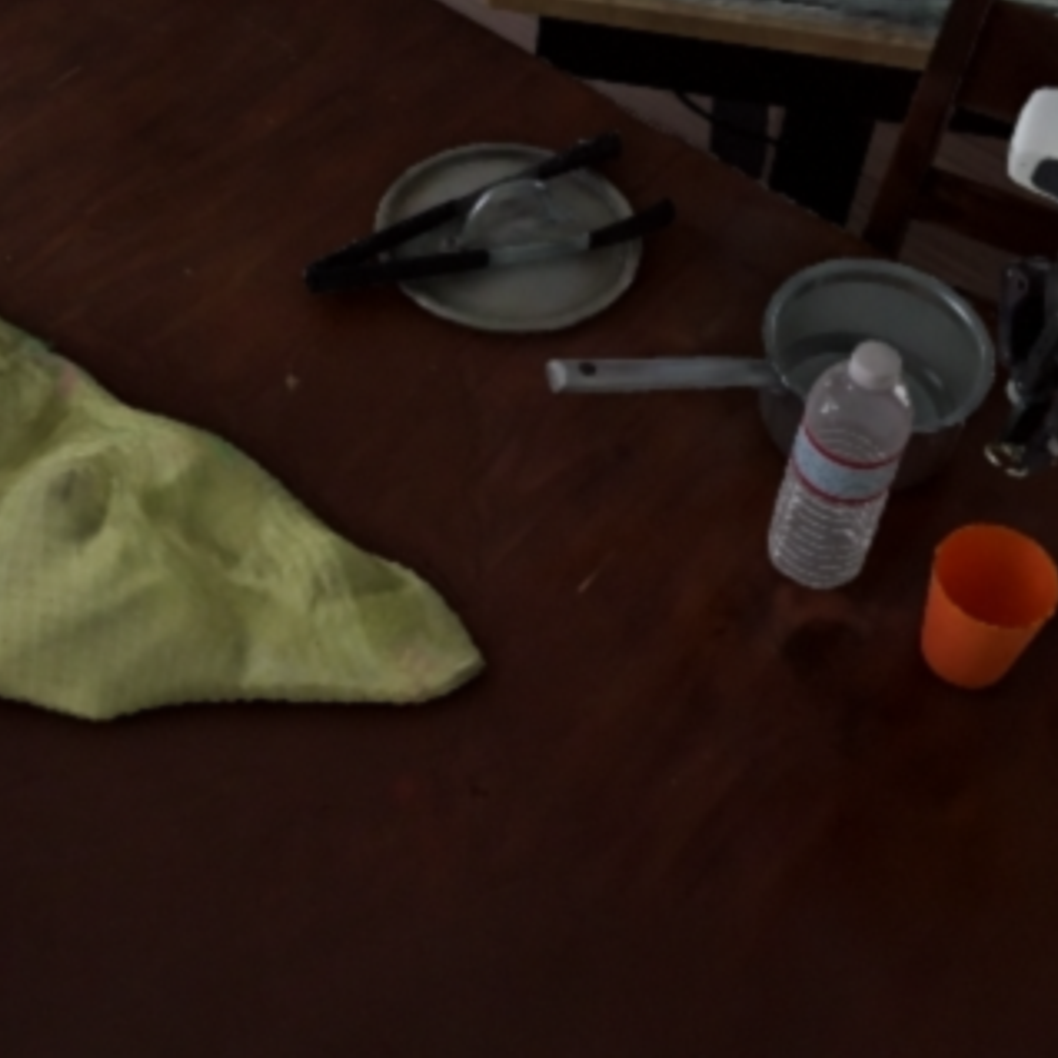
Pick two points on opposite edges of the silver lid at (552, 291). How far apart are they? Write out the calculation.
Real span ≈ 14.5 cm
Edges: (435, 313), (631, 277)
Span in pixels = √((631 - 435)² + (313 - 277)²) = 199 px
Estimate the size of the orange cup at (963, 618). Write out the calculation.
Real span ≈ 9.8 cm
Edges: (928, 662), (1028, 539)
Span in pixels = √((1028 - 928)² + (662 - 539)²) = 159 px
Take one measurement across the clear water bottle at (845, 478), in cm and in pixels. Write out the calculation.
Real span ≈ 6.2 cm
Edges: (789, 459), (887, 492)
Span in pixels = √((887 - 789)² + (492 - 459)²) = 103 px
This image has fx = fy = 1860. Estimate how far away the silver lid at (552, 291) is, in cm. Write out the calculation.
Distance from the camera = focal length × real span / span in pixels = 1860 × 14.5 / 199 = 135.5 cm
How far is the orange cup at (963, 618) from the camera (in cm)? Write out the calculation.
Distance from the camera = focal length × real span / span in pixels = 1860 × 9.8 / 159 = 114.6 cm
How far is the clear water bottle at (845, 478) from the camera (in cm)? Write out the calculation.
Distance from the camera = focal length × real span / span in pixels = 1860 × 6.2 / 103 = 112.0 cm
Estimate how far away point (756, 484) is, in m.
1.238
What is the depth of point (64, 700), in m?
1.051
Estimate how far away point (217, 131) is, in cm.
140.2
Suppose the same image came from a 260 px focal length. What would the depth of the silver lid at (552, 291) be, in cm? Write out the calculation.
Distance from the camera = focal length × real span / span in pixels = 260 × 14.5 / 199 = 18.9 cm
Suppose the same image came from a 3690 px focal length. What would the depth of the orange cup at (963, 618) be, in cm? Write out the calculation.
Distance from the camera = focal length × real span / span in pixels = 3690 × 9.8 / 159 = 227.4 cm
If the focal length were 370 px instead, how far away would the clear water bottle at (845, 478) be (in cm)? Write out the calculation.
Distance from the camera = focal length × real span / span in pixels = 370 × 6.2 / 103 = 22.3 cm
